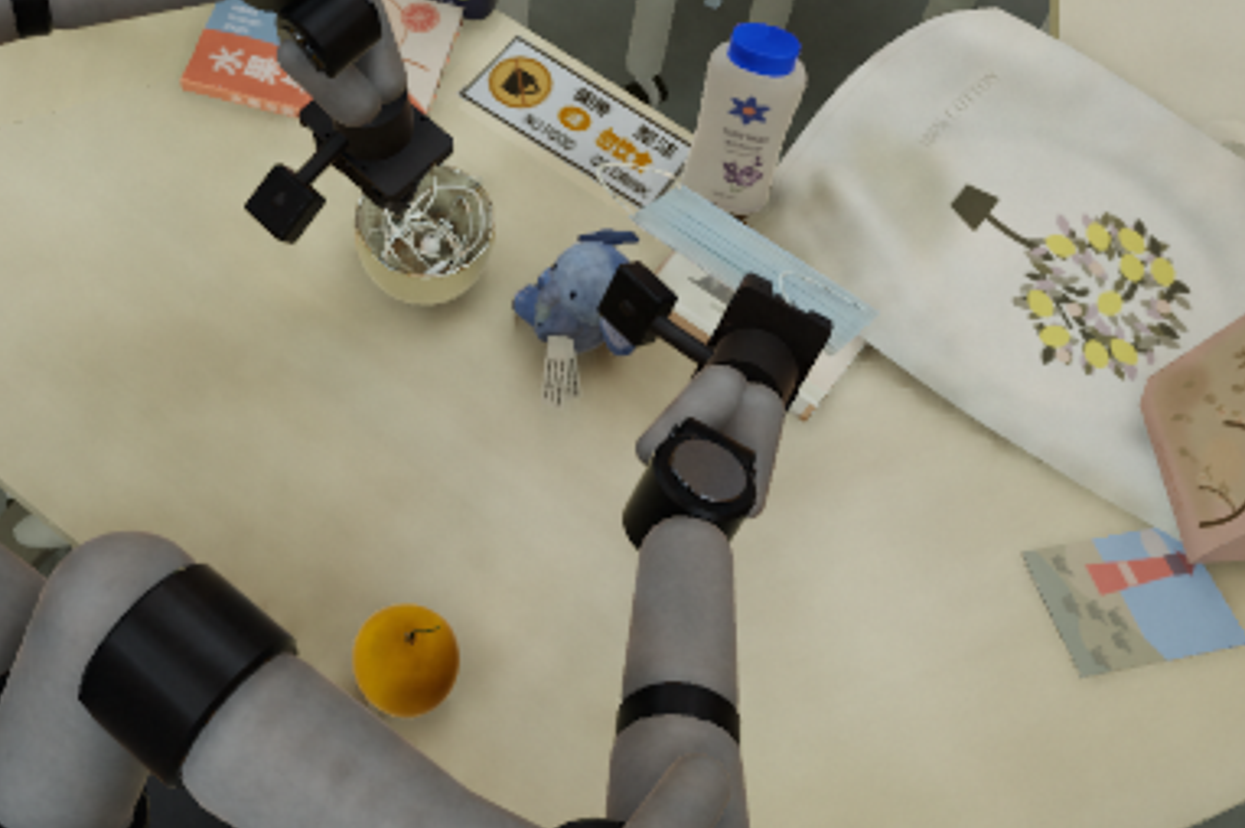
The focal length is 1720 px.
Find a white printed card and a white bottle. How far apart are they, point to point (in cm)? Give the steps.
White printed card: pixel (588, 118), depth ≈ 149.8 cm
White bottle: pixel (741, 112), depth ≈ 133.7 cm
Offset across the image ≈ 11.3 cm
Depth offset = 149.8 - 133.7 = 16.1 cm
Straight-line distance = √(offset across the image² + depth offset²) = √(11.3² + 16.1²) = 19.7 cm
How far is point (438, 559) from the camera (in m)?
1.27
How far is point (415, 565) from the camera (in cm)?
126.8
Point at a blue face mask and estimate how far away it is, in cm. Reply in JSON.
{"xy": [800, 281], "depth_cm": 124.4}
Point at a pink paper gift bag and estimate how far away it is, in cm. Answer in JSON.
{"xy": [1243, 458], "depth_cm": 125.7}
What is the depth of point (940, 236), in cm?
144.2
